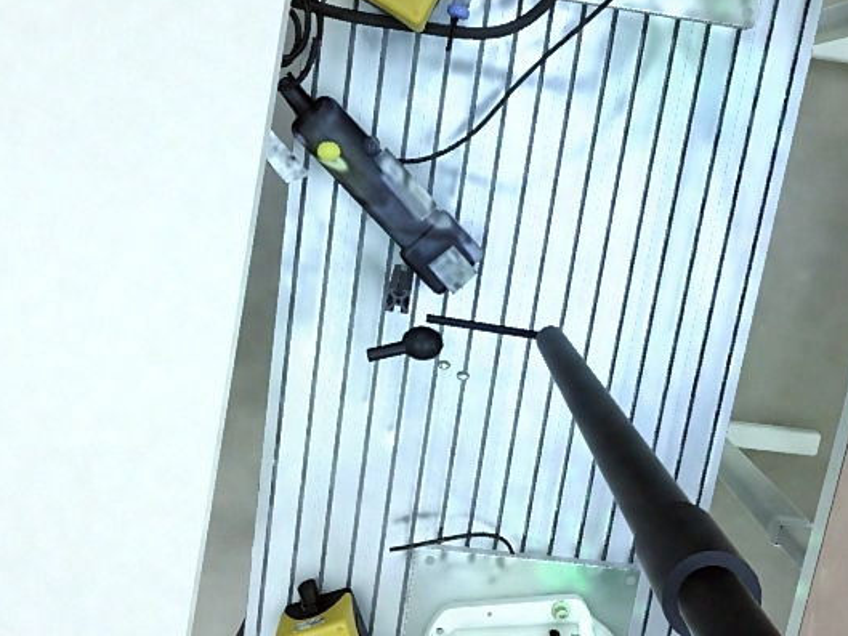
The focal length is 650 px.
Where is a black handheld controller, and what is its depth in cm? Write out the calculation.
Location: (375, 183)
Edge pixels: (289, 89), (468, 281)
Size in the image = √((468 − 289)² + (281 − 89)²) = 262 px
Physical size ≈ 24.0 cm
Distance = focal length × physical size / size in the image = 650 × 24.0 / 262 = 59.5 cm
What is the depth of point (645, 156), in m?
0.641
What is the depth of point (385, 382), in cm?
66.8
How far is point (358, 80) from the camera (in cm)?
61.6
